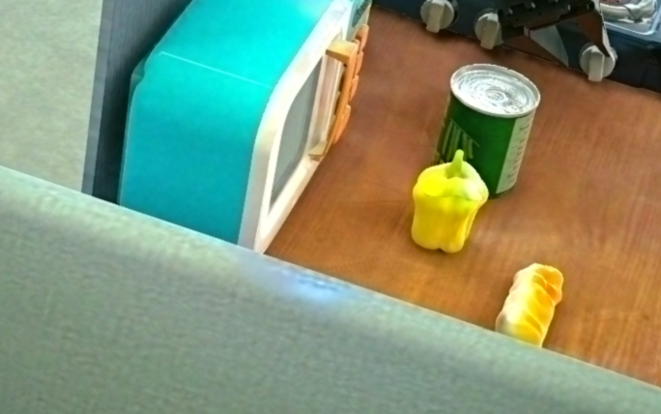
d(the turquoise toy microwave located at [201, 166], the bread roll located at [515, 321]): 0.8 ft
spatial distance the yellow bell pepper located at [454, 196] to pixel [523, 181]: 0.5 ft
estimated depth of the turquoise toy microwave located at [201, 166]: 4.1 ft
